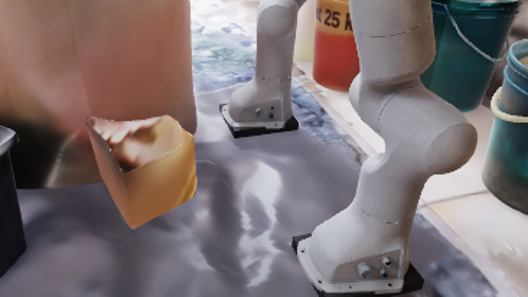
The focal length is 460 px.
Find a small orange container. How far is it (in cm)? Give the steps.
Location: (142, 159)
Edge pixels: (136, 119), (164, 213)
Size in the image = sqrt((164 - 136)^2 + (213 - 119)^2) = 98 px
Real size: about 23.5 cm
Depth = focal length * real size / size in the image = 460 * 23.5 / 98 = 110.3 cm
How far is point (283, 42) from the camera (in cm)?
126.0
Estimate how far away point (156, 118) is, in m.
1.148
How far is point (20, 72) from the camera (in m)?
1.010
